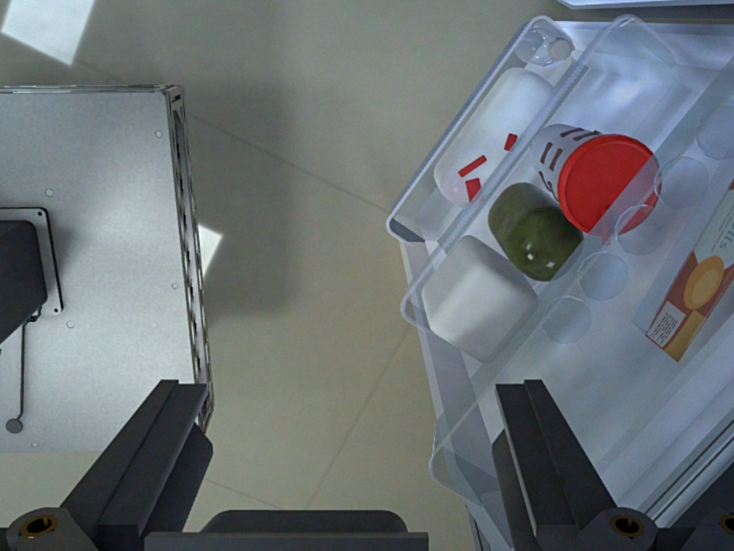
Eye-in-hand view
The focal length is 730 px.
farther from camera: the point at (722, 328) or the point at (538, 204)? -> the point at (538, 204)
quick q: the point at (500, 469) under 8.4 centimetres from the cam? -> no
Which is closer to the camera if you compare the point at (533, 500) and the point at (215, 540)? -> the point at (215, 540)
Need depth of the point at (700, 393) from the camera. -> roughly 49.4 centimetres
For this image, determine the depth of the point at (10, 248). -> roughly 104.8 centimetres
